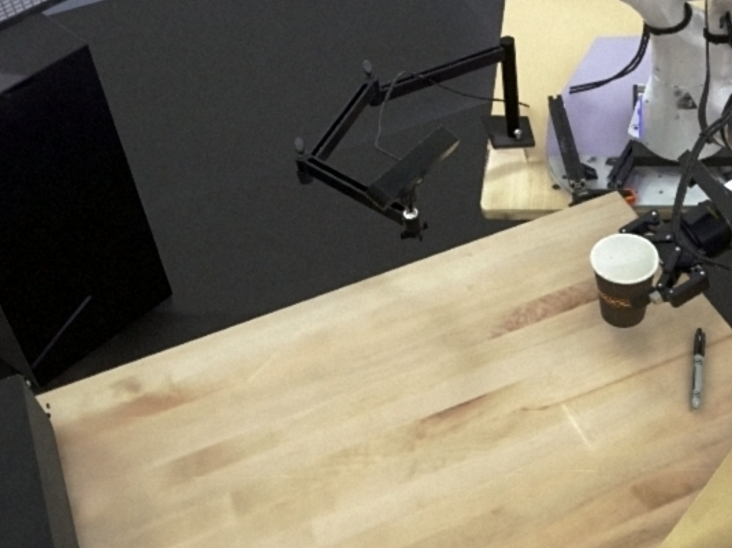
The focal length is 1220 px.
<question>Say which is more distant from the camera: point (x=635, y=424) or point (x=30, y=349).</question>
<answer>point (x=30, y=349)</answer>
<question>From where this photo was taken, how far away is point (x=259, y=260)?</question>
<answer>3.17 m</answer>
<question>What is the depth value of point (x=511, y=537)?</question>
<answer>1.46 m</answer>
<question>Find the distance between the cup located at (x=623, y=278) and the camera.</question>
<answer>1.65 m</answer>
